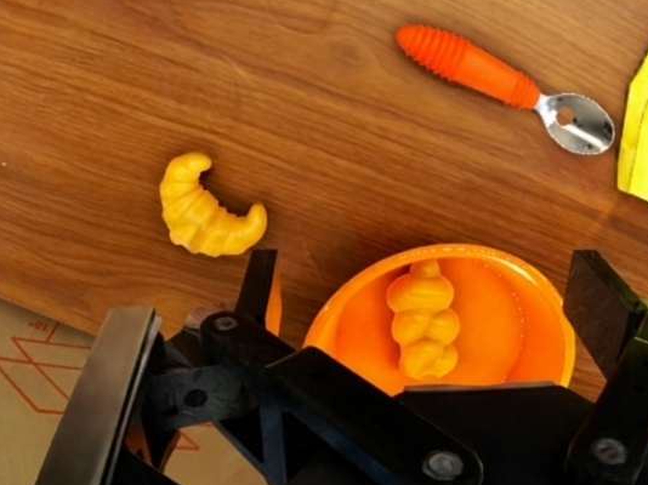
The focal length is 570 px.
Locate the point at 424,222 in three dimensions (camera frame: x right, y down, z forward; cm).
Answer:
(5.7, -1.2, 32.2)

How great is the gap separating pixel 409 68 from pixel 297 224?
10.8 centimetres

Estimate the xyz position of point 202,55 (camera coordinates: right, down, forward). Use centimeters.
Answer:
(-6.5, -10.1, 28.9)

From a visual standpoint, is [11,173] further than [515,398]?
Yes

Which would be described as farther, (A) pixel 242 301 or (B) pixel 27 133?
(B) pixel 27 133

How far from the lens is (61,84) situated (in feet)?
0.965

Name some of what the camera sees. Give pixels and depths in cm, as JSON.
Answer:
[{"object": "toy bread", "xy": [419, 338], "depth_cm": 32.2}, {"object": "spoon", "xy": [594, 132], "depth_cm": 29.6}, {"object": "toy croissant", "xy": [202, 232], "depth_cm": 30.2}]

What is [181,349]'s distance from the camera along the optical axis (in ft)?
0.378

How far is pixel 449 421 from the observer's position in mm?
91

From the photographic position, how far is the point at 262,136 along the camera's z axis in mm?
305

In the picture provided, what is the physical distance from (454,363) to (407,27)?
0.635ft

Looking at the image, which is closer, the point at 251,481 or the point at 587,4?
the point at 587,4

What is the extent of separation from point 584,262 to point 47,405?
313mm

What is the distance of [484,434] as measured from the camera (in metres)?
0.087

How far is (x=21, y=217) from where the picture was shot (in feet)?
1.061

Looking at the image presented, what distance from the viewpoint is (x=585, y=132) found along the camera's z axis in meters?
0.298

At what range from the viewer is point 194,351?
115 mm

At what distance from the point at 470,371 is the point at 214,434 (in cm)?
17.2
